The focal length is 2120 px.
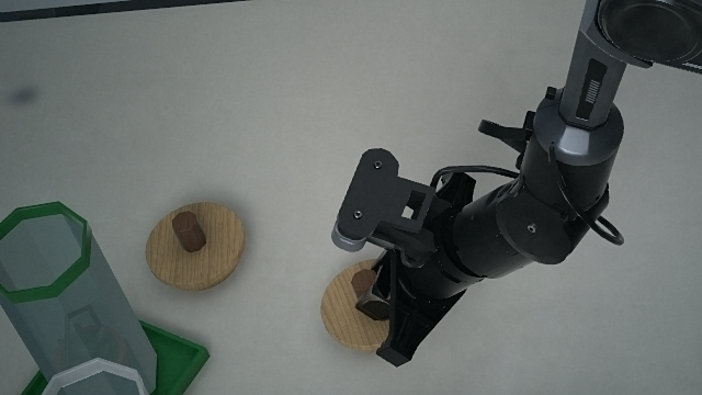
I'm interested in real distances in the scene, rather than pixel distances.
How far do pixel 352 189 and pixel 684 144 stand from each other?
0.328 meters

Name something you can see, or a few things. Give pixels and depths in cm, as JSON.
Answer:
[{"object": "wooden lid", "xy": [200, 257], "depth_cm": 169.1}]

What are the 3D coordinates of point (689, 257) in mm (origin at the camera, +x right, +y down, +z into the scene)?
(258, 45, 1610)

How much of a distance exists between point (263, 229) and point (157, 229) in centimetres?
8.6

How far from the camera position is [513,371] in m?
1.583

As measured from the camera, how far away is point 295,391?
161.6 centimetres

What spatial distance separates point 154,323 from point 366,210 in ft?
0.926

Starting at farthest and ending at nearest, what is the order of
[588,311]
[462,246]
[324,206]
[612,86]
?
[324,206] > [588,311] > [462,246] > [612,86]

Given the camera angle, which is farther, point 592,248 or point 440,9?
point 440,9

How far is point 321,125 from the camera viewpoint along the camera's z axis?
1.778 m

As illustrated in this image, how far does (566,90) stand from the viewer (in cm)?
129.9

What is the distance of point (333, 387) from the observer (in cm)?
161.0

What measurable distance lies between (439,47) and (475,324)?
292mm

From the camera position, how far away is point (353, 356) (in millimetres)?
1624

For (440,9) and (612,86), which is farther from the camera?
(440,9)

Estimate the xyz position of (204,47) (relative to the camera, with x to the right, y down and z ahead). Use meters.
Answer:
(-0.129, -0.132, 1.866)

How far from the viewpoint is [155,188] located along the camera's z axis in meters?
1.777

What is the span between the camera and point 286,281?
1684mm
